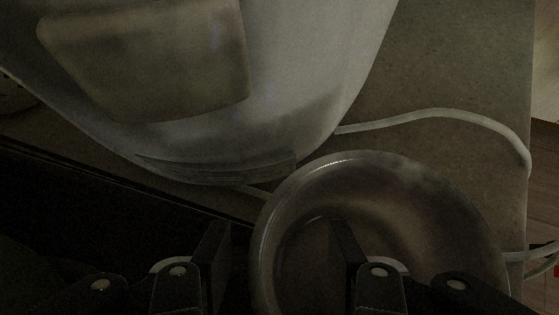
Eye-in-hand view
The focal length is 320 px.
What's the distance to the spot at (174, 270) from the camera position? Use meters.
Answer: Roughly 0.088m
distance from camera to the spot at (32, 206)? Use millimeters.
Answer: Roughly 233mm
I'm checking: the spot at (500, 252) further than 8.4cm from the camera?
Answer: Yes
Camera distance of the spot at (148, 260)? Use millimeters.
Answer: Roughly 219mm
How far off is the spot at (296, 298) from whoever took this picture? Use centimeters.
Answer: Roughly 20.4cm
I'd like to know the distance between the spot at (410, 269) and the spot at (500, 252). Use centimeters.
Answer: Roughly 7.9cm
